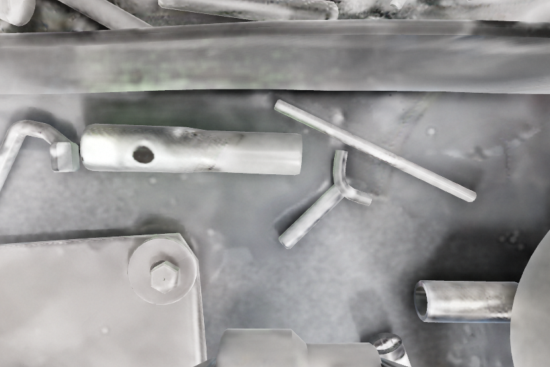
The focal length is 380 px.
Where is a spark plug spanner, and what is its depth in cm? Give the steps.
Location: (163, 156)
Opposite edges: (80, 146), (301, 153)
Size in pixels = √((301 − 80)² + (153 − 146)²) = 221 px
Physical size ≈ 9.8 cm
Distance from the camera = focal length × physical size ÷ size in pixels = 380 × 9.8 ÷ 221 = 16.9 cm
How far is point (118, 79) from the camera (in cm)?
13.9
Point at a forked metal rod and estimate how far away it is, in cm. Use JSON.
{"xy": [318, 214], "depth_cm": 18.6}
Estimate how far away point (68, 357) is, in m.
0.196
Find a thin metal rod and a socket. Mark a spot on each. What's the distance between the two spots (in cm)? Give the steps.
Thin metal rod: pixel (415, 169), depth ≈ 18.4 cm
Socket: pixel (433, 309), depth ≈ 17.6 cm
Offset in the image plane ≈ 6.5 cm
Depth offset = 18.4 − 17.6 = 0.8 cm
Distance = √(offset in the image plane² + depth offset²) = √(6.5² + 0.8²) = 6.5 cm
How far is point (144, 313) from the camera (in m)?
0.195
